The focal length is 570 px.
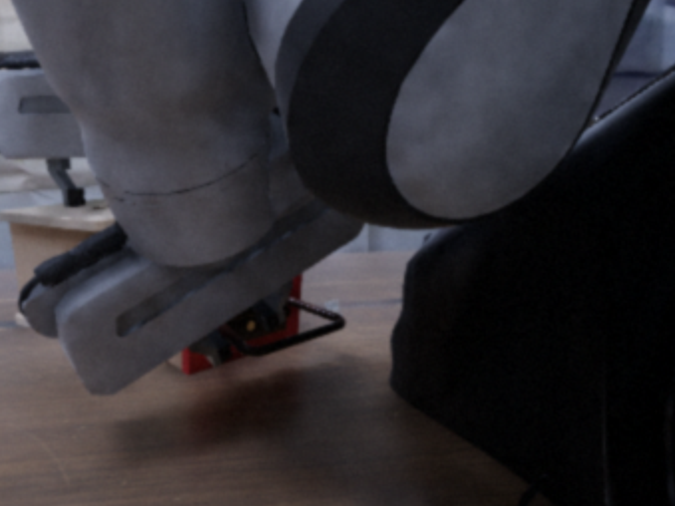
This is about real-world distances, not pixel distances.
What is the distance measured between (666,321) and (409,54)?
0.136 m

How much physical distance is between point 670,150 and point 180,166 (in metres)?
0.177

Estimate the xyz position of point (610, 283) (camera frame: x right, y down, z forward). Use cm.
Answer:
(9.5, 1.1, 20.6)

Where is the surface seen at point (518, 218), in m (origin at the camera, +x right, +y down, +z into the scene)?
(0.079, -0.015, 0.258)

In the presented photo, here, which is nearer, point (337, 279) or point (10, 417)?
point (10, 417)

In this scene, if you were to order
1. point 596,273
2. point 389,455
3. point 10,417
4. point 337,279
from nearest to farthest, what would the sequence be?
point 596,273 → point 389,455 → point 10,417 → point 337,279

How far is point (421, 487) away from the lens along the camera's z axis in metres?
0.284

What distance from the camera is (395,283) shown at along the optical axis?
0.682 metres

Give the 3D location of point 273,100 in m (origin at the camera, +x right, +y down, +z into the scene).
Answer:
(-0.029, -0.067, 0.253)

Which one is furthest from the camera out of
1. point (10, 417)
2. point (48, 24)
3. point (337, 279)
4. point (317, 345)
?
point (337, 279)

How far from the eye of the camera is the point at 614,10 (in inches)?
6.00

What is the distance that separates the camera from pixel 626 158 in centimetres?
20.5

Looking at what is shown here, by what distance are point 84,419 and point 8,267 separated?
1.777 ft

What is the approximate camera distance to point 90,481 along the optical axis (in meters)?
0.282

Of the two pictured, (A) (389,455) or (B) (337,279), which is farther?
(B) (337,279)

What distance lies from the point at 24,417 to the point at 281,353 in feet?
0.634

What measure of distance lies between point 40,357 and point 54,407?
10.4 centimetres

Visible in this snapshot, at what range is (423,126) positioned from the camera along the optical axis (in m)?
0.148

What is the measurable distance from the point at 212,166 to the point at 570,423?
0.609ft

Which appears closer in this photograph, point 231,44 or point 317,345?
point 231,44

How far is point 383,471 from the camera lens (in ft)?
0.973

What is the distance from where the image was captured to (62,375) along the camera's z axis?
16.25 inches

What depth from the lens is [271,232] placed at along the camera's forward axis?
1.067 feet
